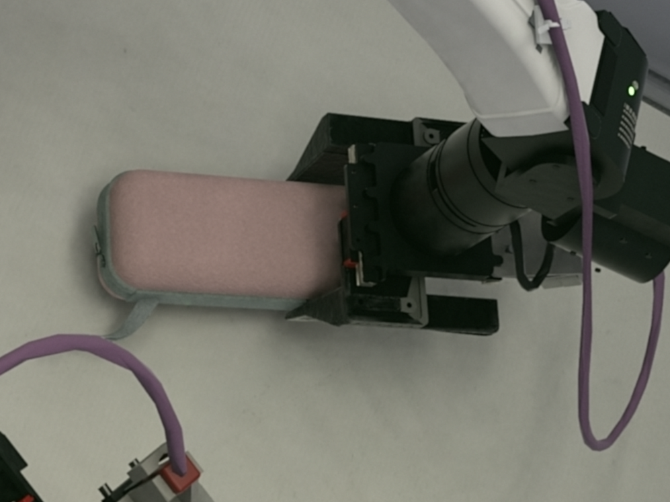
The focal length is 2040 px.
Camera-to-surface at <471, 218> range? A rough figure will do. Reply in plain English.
I'd say 1.1m.
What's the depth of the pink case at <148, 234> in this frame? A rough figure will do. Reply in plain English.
About 1.1m from the camera.
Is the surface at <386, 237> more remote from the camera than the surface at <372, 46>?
no
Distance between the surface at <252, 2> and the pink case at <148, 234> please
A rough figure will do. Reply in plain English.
The distance is about 0.2m.
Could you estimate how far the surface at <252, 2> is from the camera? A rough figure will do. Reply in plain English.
Somewhere near 1.3m.
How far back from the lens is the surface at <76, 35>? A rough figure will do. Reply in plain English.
I'd say 1.2m.
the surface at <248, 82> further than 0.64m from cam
yes
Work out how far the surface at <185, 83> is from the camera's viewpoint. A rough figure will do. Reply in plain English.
Approximately 1.2m.
